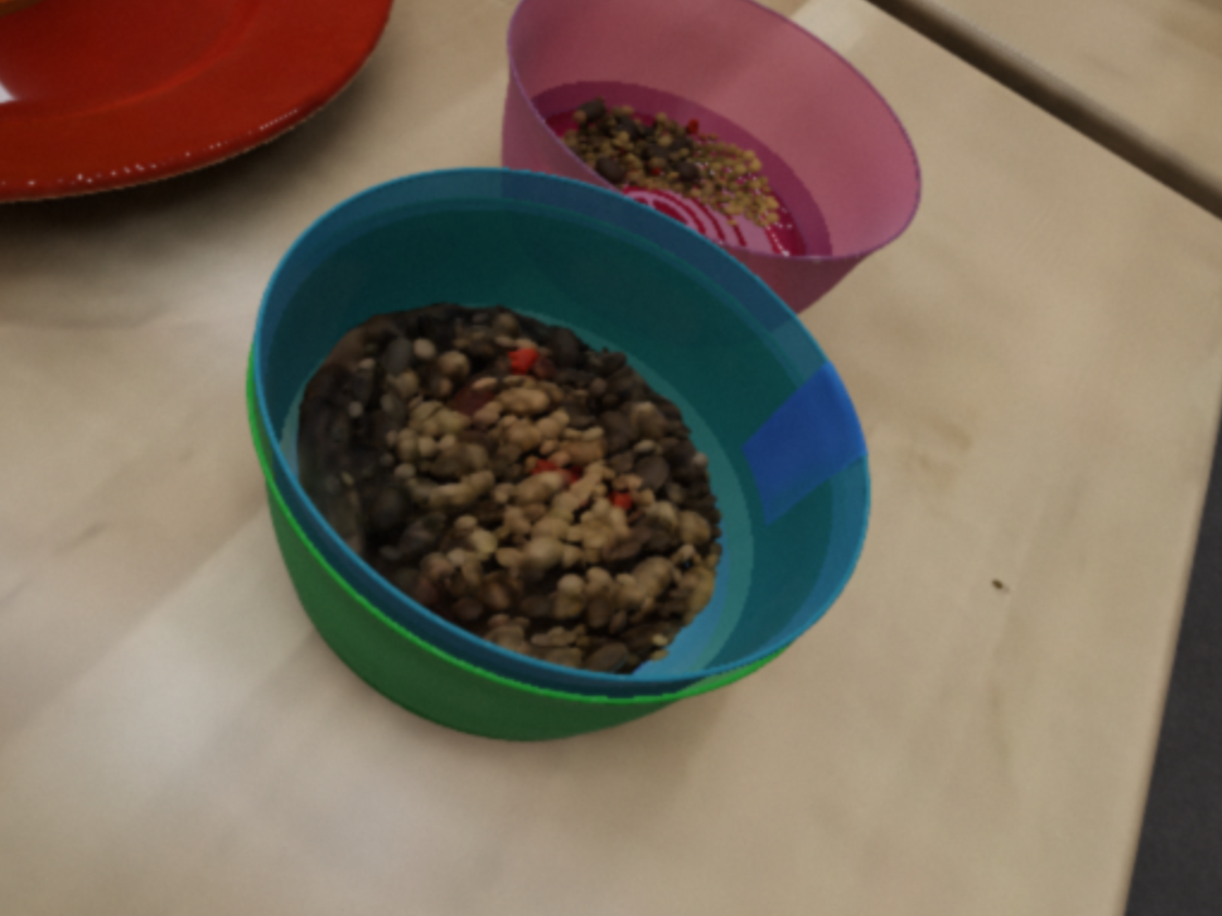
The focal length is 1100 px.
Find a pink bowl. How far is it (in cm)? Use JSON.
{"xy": [797, 82], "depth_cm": 33.4}
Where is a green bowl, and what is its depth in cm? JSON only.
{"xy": [491, 713], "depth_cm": 19.2}
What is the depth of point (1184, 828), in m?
1.49
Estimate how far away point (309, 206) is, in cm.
29.1
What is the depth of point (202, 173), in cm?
28.7
